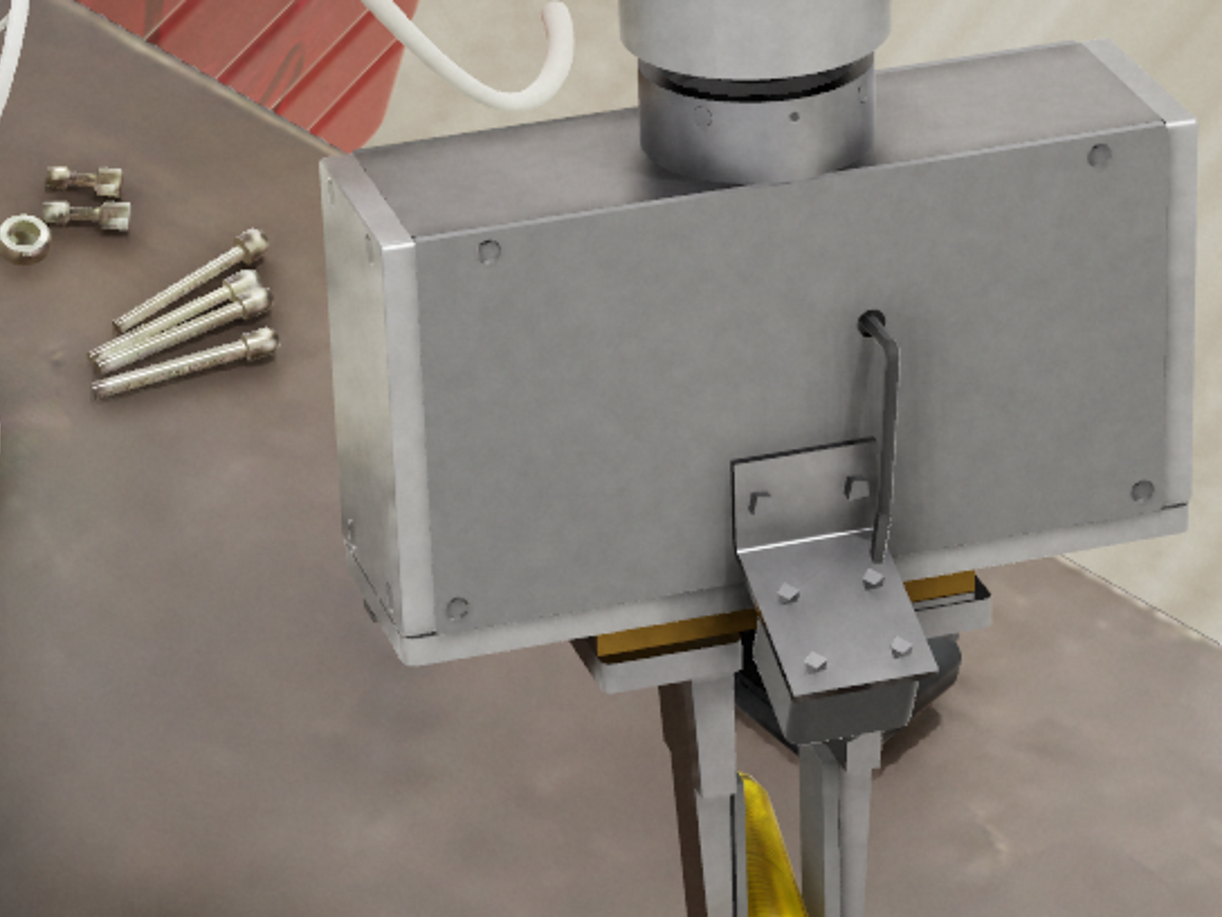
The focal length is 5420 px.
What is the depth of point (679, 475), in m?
0.967
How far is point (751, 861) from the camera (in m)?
1.046
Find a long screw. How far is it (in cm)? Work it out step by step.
Pixel: (196, 362)
Endpoints: (92, 391), (278, 338)
Span in the image = sqrt((278 - 92)^2 + (391 - 338)^2) = 193 px
Real span ≈ 4.6 cm
Distance from the camera = focal length * real span / span in the image = 5420 * 4.6 / 193 = 129.2 cm
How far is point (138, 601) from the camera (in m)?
1.223
